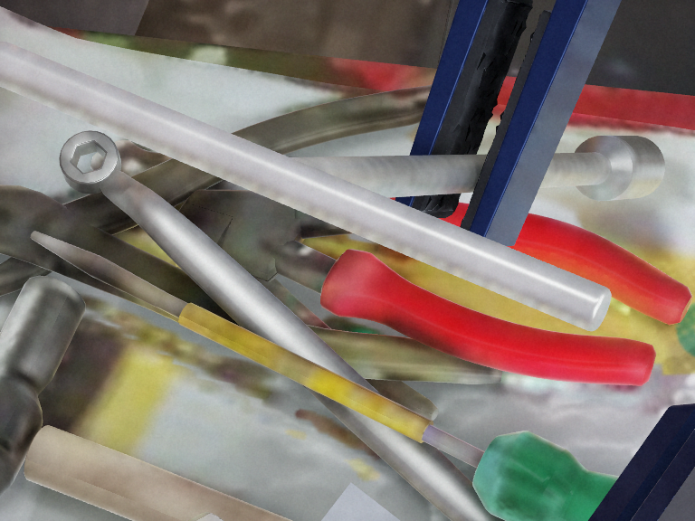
Relative to the camera, the green screwdriver located at (520, 459) sits at a depth of 32.3in.
From where the picture was taken, the silver ring spanner located at (256, 300) is about 34.4in away.
From where the picture was taken, the red handled pliers located at (367, 287) is about 34.4in away.
Relative to the camera, pixel (430, 330) sits at a depth of 34.1in.
The red handled pliers located at (367, 287) and the green screwdriver located at (520, 459) are 3.5in apart.
Of pixel (659, 430) and pixel (24, 267), the one nearer the lens is pixel (659, 430).
Along the camera's viewing axis, pixel (80, 251) is 34.9in out.
